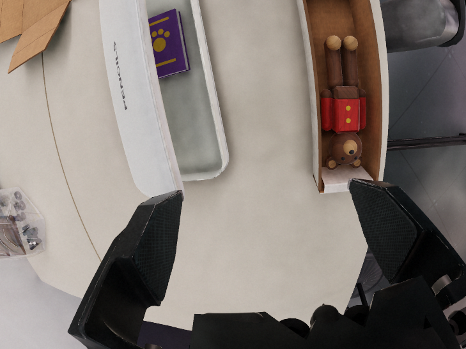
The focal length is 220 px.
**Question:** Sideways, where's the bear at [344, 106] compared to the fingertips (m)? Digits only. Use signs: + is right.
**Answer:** 0.069

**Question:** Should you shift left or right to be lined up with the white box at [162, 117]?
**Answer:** left

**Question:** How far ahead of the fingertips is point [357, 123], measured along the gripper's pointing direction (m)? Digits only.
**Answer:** 0.069

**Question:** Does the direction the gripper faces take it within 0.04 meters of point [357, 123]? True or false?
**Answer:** false

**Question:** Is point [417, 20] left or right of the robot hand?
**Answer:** right

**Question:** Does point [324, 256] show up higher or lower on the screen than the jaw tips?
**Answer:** lower

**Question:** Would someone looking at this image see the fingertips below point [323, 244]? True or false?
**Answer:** false

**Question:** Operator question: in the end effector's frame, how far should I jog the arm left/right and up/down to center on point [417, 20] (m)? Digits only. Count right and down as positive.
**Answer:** 0.261, -0.157

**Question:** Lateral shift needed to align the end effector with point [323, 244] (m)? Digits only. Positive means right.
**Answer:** 0.086

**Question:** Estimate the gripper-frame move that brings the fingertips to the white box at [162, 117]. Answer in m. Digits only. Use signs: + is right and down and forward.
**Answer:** -0.059, -0.026, 0.037

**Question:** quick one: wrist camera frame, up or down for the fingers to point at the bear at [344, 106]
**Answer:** up

